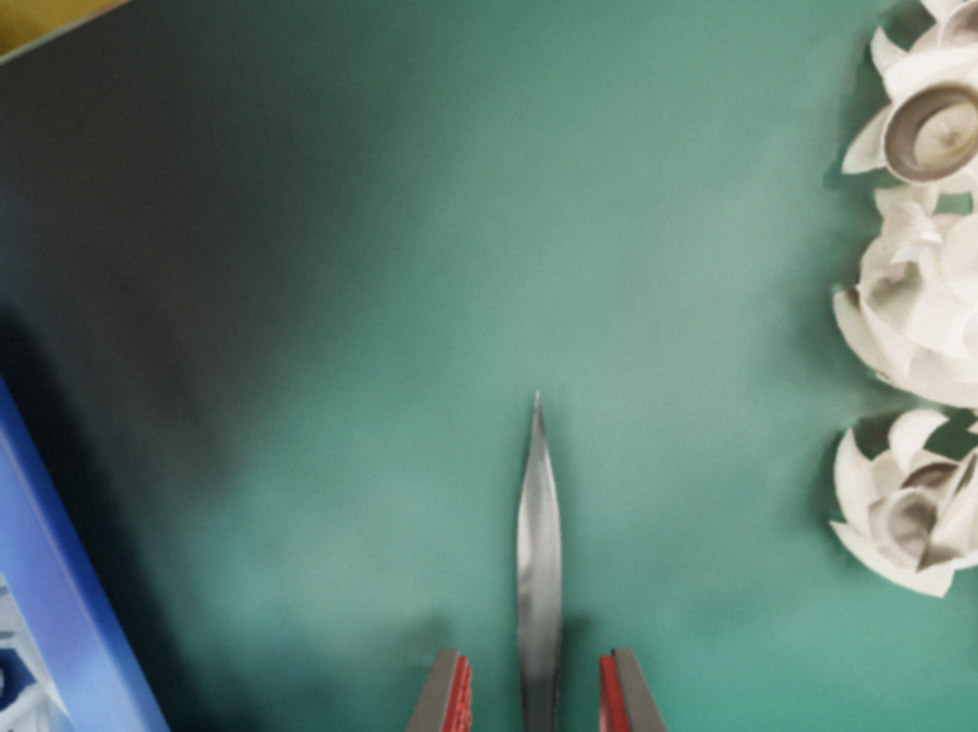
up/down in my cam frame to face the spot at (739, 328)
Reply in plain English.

In image space, the end effector points at the spot at (739, 328) after moving up.

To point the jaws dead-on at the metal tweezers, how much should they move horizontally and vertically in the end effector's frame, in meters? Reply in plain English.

Aiming the tool tip at the metal tweezers without moving forward requires 0.001 meters to the left and 0.008 meters up.

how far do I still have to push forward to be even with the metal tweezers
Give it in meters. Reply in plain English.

The gripper's remaining advance to be level with the metal tweezers is 0.025 meters.

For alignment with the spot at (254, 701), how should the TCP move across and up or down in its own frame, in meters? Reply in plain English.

Aligning the claw with the spot at (254, 701) in the tool frame takes 0.079 meters to the left and 0.019 meters down.

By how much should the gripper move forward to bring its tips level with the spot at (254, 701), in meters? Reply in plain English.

To be level with the spot at (254, 701), the gripper must still advance 0.030 meters.

